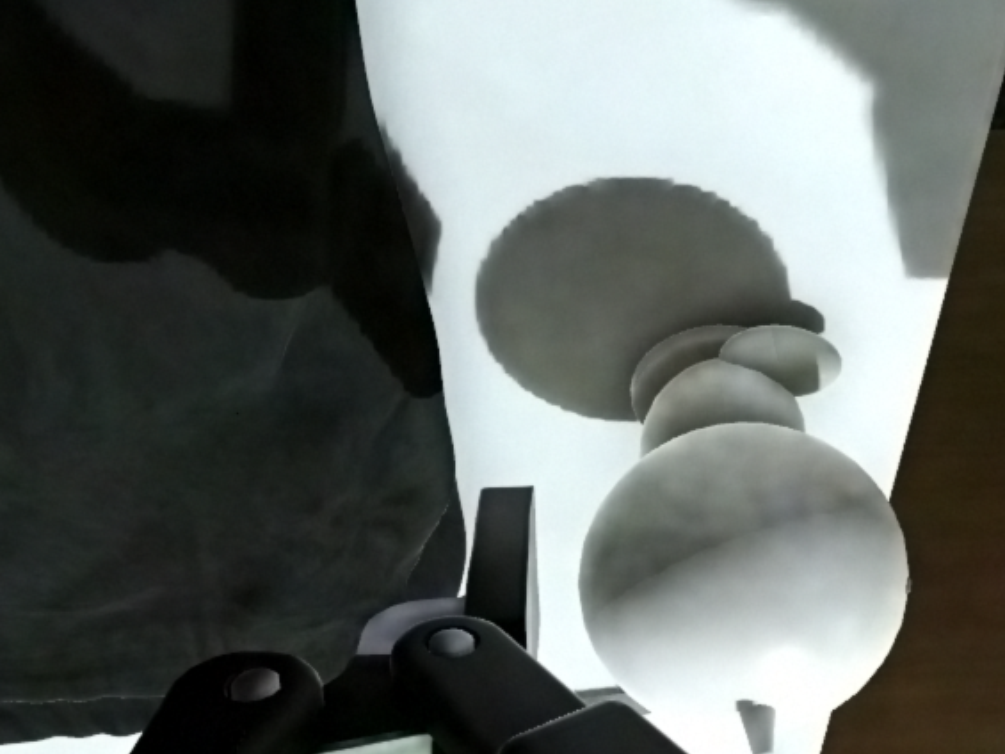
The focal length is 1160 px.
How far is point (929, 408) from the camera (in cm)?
74.4
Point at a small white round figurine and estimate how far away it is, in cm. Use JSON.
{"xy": [788, 594], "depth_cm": 14.7}
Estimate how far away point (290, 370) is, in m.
0.173
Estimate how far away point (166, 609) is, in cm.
21.6
